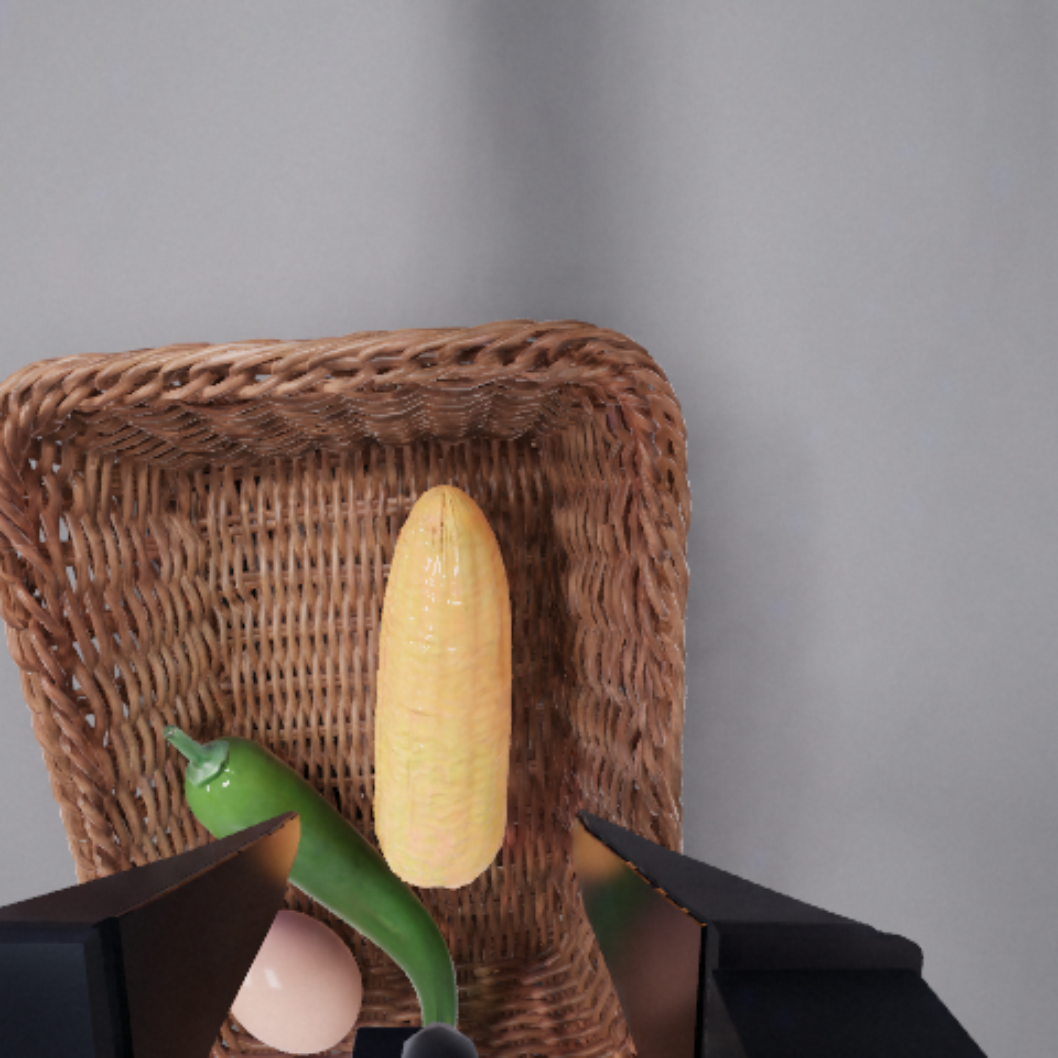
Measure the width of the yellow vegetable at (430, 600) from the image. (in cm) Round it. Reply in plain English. The physical width of the yellow vegetable at (430, 600) comes out to 4 centimeters.
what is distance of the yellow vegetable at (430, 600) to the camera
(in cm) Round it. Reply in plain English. The estimated depth of the yellow vegetable at (430, 600) from the camera is 20 centimeters.
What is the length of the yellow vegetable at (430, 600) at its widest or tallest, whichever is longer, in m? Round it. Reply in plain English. Tip to tip, the yellow vegetable at (430, 600) measures about 0.13 meters.
